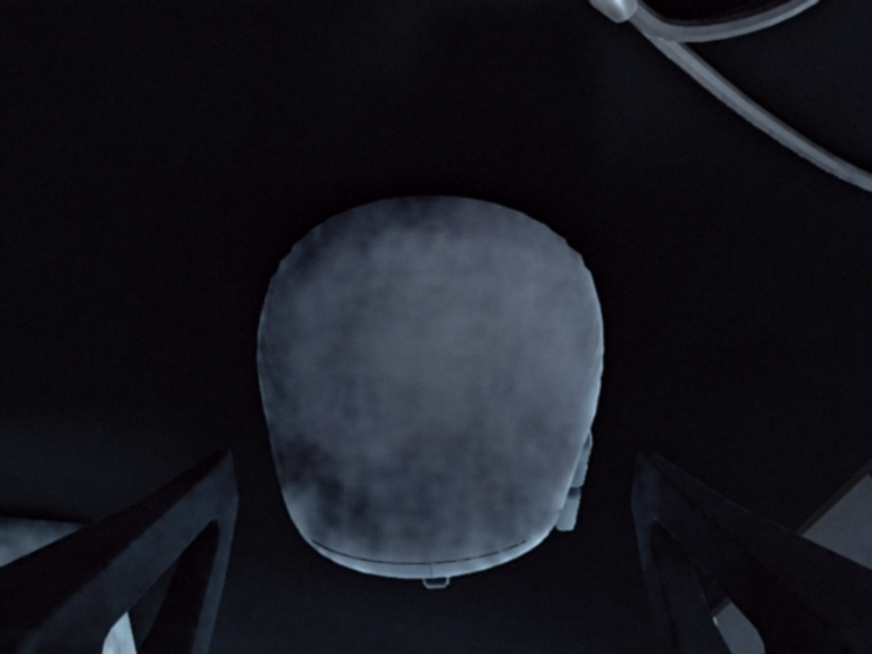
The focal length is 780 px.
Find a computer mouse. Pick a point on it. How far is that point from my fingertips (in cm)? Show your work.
Where the fingertips would meet: at (434, 474), depth ≈ 16.6 cm
Computer mouse: at (439, 409), depth ≈ 12.1 cm
Forward = object depth - fingertip depth = 12.1 - 16.6 = -4.5 cm
Right of the fingertips ≈ 0.1 cm
Down from the fingertips ≈ -1.8 cm
Distance = √(forward² + right² + down²) = √((-4.5)² + 0.1² + (-1.8)²) = 4.8 cm
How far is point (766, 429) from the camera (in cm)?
18.3
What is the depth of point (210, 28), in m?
0.107
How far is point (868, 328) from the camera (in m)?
0.155
